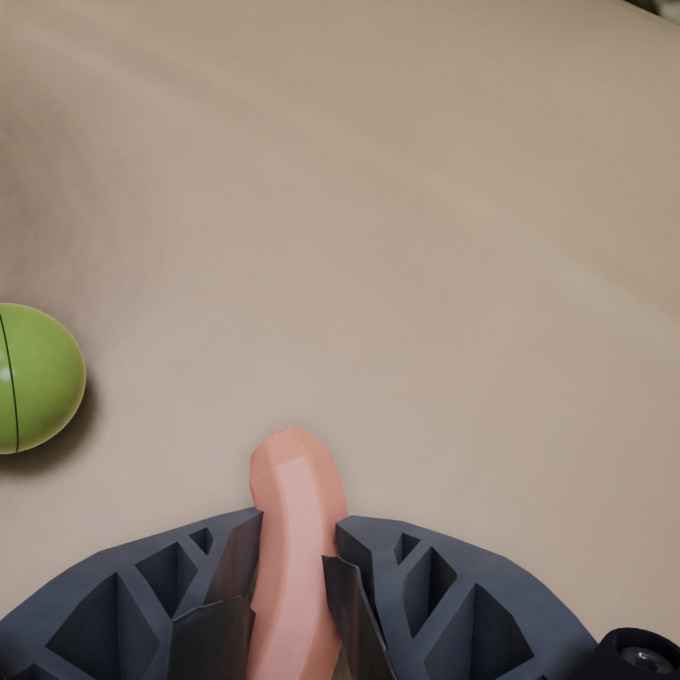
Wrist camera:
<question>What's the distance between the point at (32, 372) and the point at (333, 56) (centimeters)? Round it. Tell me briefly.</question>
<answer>Taking depth into account, the point at (32, 372) and the point at (333, 56) are 17 cm apart.</answer>
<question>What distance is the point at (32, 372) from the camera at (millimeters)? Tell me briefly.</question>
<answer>The point at (32, 372) sits 126 mm from the camera.</answer>
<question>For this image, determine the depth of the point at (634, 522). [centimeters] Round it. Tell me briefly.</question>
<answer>The z-distance from the camera to the point at (634, 522) is 17 cm.</answer>
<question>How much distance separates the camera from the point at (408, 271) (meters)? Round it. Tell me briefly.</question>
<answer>Relative to the camera, the point at (408, 271) sits at a depth of 0.19 m.</answer>
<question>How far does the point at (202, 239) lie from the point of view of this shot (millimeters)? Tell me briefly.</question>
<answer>Along the camera's viewing axis, the point at (202, 239) is 186 mm out.</answer>
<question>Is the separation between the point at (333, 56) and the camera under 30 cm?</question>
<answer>Yes</answer>
